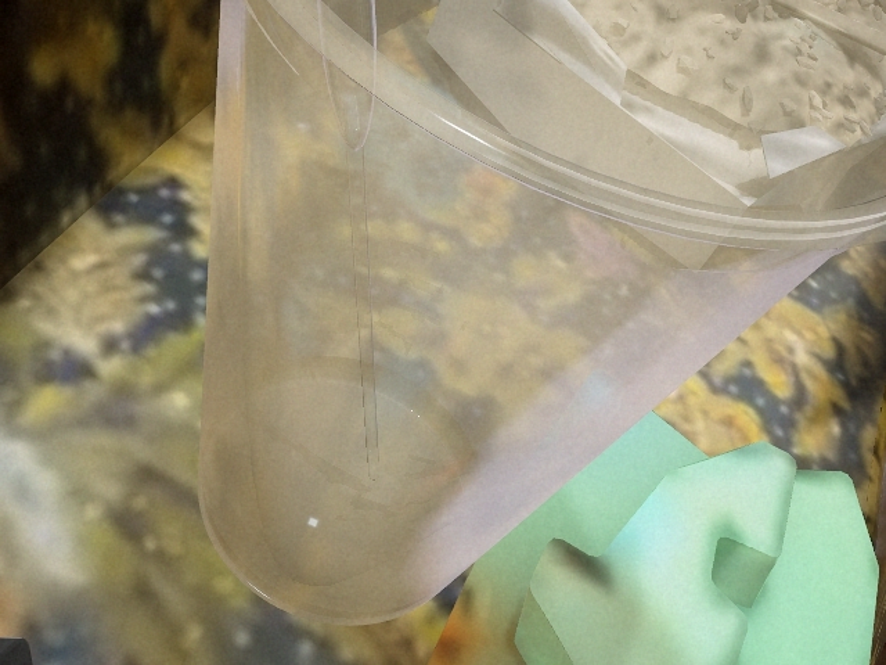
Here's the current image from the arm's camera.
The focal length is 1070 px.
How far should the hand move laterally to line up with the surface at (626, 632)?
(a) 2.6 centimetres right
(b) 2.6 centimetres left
a
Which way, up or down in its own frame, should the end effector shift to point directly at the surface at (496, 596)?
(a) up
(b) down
b
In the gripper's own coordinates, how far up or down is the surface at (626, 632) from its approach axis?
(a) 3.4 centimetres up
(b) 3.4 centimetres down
b
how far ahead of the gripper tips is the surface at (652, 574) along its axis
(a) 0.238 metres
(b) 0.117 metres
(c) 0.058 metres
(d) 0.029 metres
c
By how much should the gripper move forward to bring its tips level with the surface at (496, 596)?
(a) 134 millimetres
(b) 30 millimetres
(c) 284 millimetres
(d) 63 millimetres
d
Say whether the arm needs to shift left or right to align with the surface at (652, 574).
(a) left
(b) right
b
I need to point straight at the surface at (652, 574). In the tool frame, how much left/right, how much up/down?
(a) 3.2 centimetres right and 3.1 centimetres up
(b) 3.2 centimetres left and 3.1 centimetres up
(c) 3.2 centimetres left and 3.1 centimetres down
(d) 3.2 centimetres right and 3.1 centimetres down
d
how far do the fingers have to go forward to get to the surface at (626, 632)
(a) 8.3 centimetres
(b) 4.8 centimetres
b
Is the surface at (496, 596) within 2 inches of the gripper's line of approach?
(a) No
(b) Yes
b
